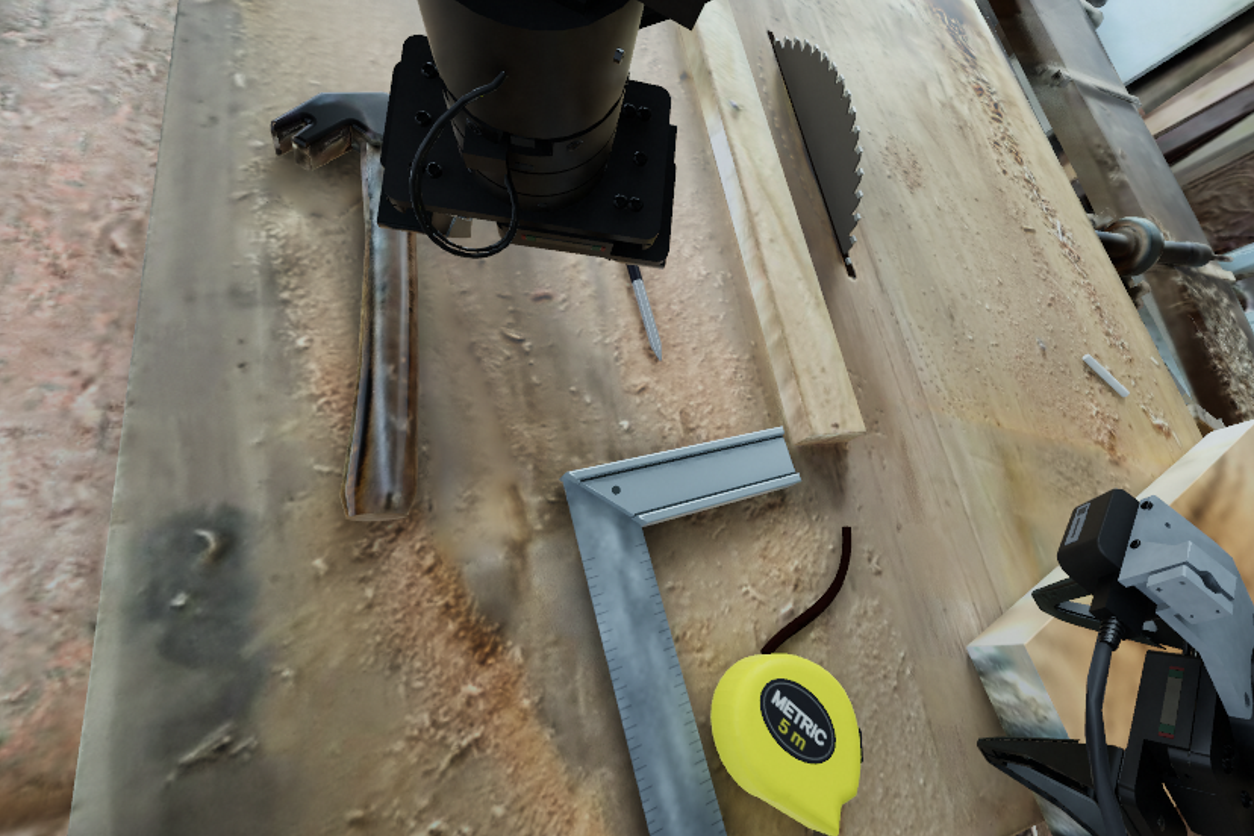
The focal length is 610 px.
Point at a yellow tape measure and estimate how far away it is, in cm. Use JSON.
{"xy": [764, 741], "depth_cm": 32.2}
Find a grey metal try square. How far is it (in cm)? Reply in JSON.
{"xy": [629, 626], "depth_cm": 34.4}
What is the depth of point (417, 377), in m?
0.35
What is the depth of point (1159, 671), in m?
0.26
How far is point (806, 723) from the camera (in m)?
0.33
